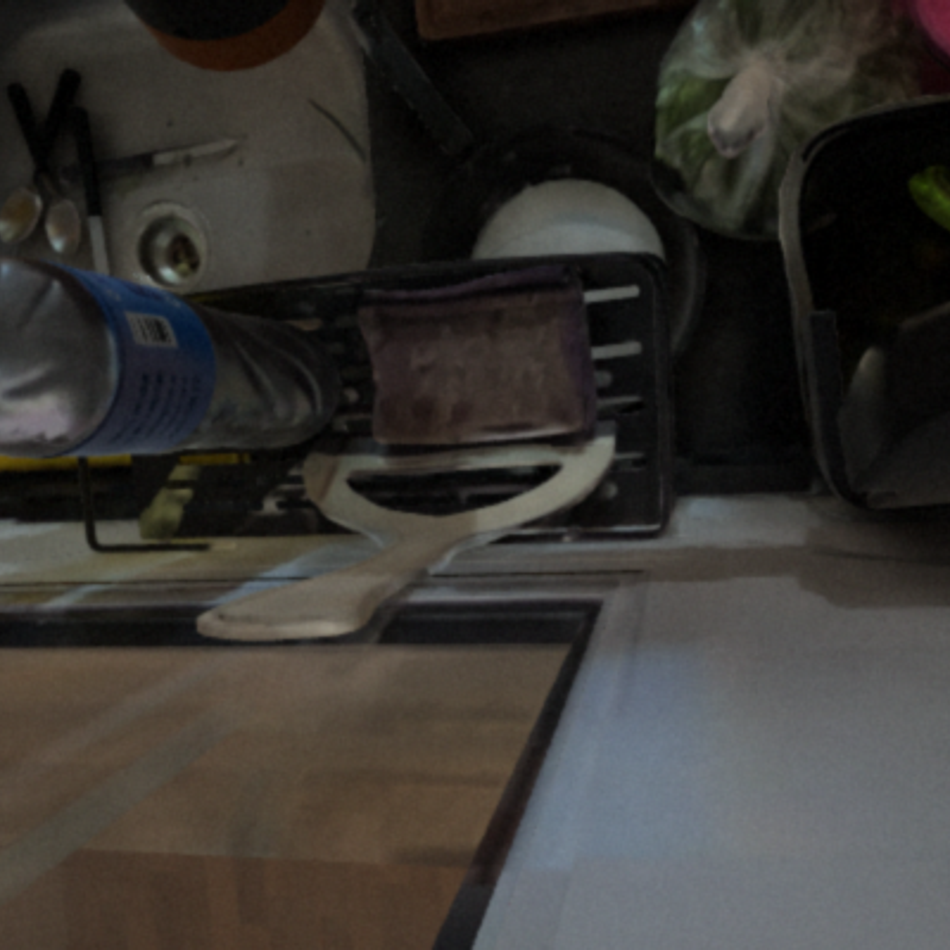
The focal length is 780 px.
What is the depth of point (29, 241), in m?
0.827
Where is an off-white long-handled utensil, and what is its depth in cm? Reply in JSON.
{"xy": [414, 542], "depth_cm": 34.9}
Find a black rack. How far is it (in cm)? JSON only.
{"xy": [651, 488], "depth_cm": 39.5}
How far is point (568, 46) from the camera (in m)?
0.564
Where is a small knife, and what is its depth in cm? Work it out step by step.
Position in the image: (162, 157)
Edge pixels: (95, 170), (237, 141)
Size in the image = √((237 - 95)² + (170 - 141)²) = 145 px
Physical size ≈ 15.5 cm
Distance = focal length · physical size / size in the image = 780 · 15.5 / 145 = 83.4 cm
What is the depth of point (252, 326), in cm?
35.5
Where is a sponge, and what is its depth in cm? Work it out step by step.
Position in the image: (530, 347)
Edge pixels: (373, 372), (591, 345)
Size in the image = √((591 - 373)² + (372 - 345)²) = 220 px
Physical size ≈ 11.0 cm
Distance = focal length · physical size / size in the image = 780 · 11.0 / 220 = 39.0 cm
